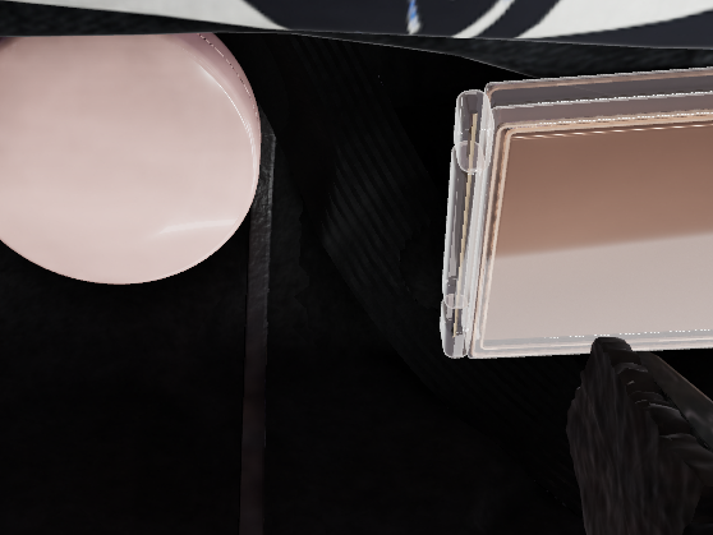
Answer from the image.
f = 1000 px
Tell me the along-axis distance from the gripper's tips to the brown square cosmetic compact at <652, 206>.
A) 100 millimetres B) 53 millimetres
B)

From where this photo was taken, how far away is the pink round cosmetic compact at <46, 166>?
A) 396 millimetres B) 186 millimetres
B)

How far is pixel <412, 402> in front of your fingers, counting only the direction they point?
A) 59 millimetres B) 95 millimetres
A)

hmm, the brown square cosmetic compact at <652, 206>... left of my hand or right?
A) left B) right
B)

